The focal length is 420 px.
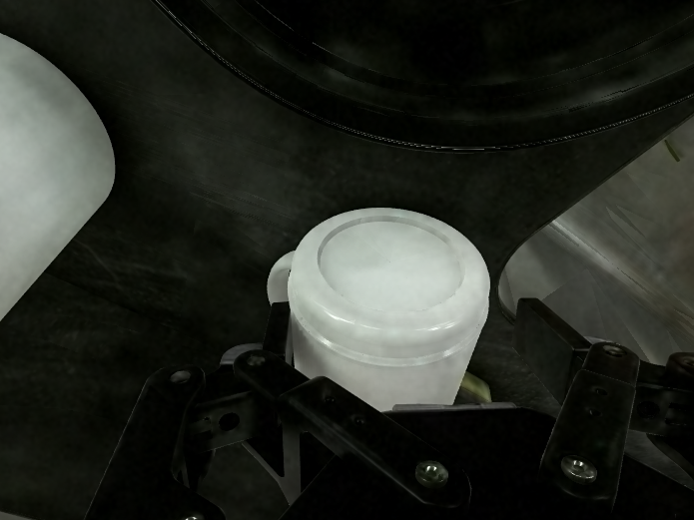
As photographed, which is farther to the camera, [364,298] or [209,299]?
[209,299]

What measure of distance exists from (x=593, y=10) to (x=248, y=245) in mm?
146

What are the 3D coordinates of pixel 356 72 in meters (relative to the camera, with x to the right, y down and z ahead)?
(0.002, -0.047, 0.106)

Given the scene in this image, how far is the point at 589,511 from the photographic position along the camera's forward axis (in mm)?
67

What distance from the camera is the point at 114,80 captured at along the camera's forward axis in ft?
0.474

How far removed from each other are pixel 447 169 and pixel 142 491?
0.440 ft

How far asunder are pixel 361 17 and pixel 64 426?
200 mm

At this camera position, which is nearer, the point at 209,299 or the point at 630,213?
the point at 209,299

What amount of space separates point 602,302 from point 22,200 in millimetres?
338

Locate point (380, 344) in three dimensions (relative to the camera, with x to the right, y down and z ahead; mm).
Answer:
(10, 24, 119)

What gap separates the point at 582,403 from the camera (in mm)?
89

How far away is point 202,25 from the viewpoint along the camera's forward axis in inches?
3.58

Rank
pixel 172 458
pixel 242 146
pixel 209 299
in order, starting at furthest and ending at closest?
pixel 209 299
pixel 242 146
pixel 172 458

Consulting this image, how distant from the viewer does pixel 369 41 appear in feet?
0.361

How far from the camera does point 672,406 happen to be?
0.113m

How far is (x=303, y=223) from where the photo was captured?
17.8 cm

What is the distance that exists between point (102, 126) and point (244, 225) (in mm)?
63

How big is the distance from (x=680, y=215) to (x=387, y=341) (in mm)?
325

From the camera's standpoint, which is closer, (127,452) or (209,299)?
(127,452)

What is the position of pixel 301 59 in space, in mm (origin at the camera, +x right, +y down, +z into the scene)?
(-11, -48, 101)

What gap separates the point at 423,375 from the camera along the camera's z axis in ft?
0.421

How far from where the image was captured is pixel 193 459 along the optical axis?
0.106 metres

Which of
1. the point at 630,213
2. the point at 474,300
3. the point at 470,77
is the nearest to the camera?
the point at 470,77
